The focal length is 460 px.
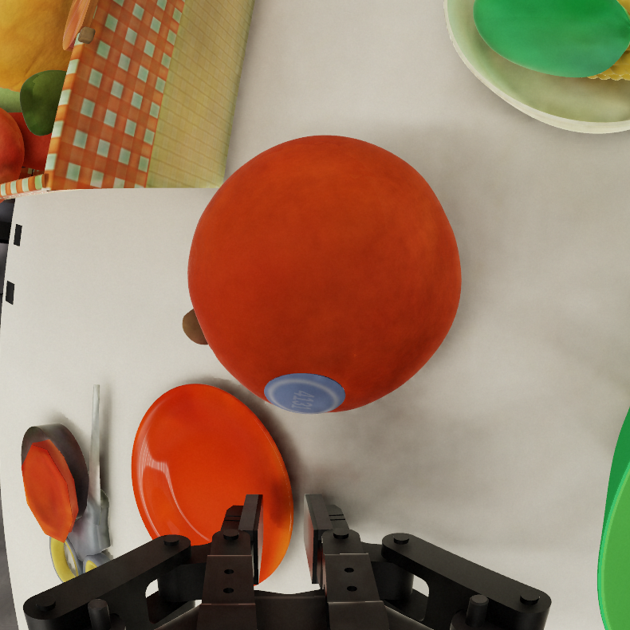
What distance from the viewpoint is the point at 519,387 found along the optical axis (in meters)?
0.142

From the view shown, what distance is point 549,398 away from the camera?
137 mm

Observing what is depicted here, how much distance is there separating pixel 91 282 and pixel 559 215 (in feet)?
0.836

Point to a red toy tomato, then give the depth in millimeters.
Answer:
[302,301], 101 millimeters

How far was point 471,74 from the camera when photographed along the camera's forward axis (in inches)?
5.86

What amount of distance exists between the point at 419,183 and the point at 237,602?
0.361 feet

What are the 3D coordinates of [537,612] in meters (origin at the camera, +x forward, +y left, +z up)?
(0.084, -0.054, -0.069)

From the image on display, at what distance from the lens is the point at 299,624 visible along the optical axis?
0.087 metres

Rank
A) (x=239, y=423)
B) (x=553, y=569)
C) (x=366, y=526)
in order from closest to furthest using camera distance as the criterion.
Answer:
(x=553, y=569)
(x=366, y=526)
(x=239, y=423)

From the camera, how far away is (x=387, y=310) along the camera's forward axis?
105mm

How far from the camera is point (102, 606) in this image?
8.5cm

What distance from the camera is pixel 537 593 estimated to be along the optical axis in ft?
0.294

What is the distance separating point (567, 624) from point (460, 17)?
0.212 m

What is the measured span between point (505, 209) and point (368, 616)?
0.422ft

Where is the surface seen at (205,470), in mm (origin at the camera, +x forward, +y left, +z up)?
(208, 52, -75)

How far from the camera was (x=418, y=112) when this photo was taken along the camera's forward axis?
0.525 ft

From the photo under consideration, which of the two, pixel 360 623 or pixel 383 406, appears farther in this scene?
pixel 383 406
